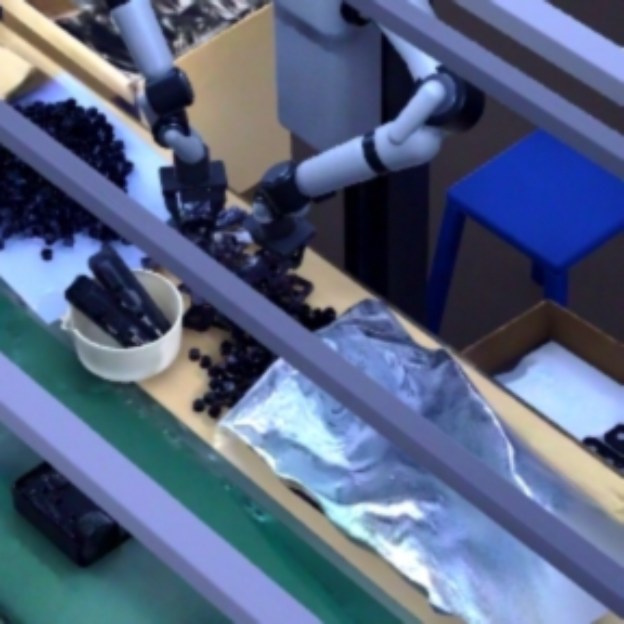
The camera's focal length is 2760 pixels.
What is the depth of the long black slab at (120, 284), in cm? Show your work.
True span ~ 15.8 cm
Opposite edges: (97, 253), (157, 333)
Span in the image = sqrt((157 - 97)**2 + (333 - 253)**2) = 100 px
Distance from the camera = focal length * true span / span in the image = 2760 * 15.8 / 100 = 436.1 cm
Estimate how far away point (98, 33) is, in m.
4.84
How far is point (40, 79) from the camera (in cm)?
479.1
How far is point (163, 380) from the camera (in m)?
4.26
